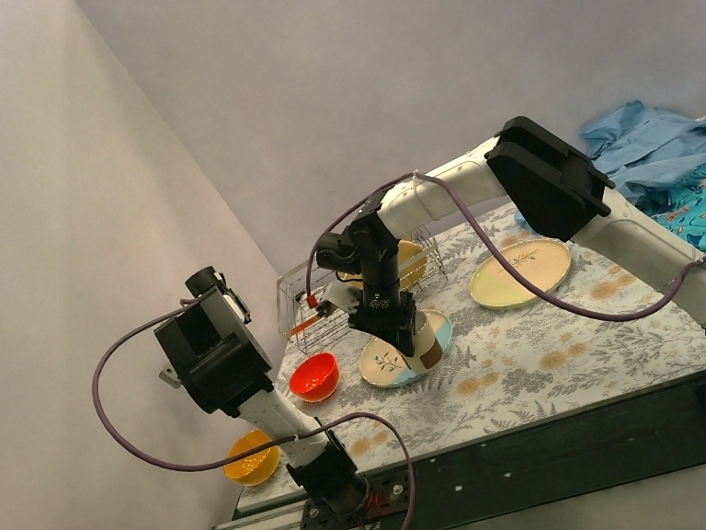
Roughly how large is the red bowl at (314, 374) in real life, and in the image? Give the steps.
True size ≈ 10.3 cm
Opposite edges: (299, 397), (336, 360)
Size in the image = √((336 - 299)² + (397 - 360)²) = 52 px
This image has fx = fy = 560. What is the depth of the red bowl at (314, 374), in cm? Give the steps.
Distance from the camera = focal length × true size / size in the image = 560 × 10.3 / 52 = 110.9 cm
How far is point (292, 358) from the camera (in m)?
1.35
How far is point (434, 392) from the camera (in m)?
0.99
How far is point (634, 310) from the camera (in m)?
0.90
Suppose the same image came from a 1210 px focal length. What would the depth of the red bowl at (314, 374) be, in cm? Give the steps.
Distance from the camera = focal length × true size / size in the image = 1210 × 10.3 / 52 = 239.7 cm
